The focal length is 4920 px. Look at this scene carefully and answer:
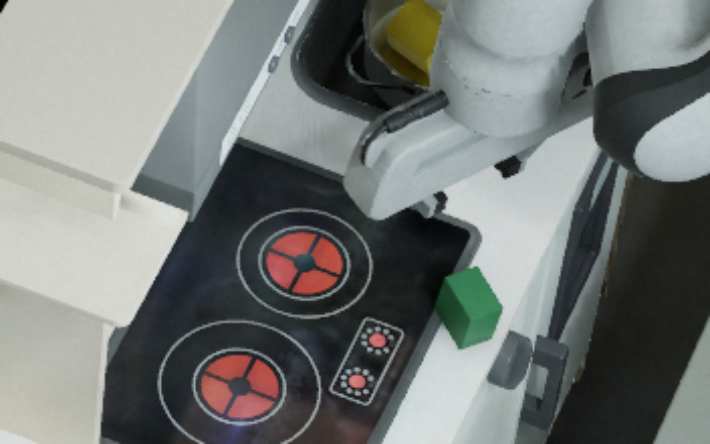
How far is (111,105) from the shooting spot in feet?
9.399

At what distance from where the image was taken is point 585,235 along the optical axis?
3.651 m

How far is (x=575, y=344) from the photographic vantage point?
3813 mm

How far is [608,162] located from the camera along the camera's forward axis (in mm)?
3527

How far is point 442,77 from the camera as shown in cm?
314.0

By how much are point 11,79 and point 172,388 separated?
0.418 meters

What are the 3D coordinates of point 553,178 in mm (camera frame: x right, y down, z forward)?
(136, -30, 3372)

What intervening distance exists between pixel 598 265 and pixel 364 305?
1.678 feet

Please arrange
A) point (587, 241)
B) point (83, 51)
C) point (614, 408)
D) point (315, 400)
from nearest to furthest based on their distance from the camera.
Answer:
point (83, 51) → point (315, 400) → point (587, 241) → point (614, 408)

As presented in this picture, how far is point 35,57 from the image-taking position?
288.1 centimetres

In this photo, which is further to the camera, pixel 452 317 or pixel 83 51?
pixel 452 317

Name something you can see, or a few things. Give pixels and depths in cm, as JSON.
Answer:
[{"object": "green block", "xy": [470, 311], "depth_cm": 324.8}]

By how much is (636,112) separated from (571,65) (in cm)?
13.5

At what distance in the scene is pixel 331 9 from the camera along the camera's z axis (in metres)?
3.449

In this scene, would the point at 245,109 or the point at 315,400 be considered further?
the point at 315,400

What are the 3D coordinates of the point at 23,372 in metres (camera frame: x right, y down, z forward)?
(-0.212, 0.096, 3.145)

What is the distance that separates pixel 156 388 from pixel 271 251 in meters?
0.139

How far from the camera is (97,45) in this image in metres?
2.891
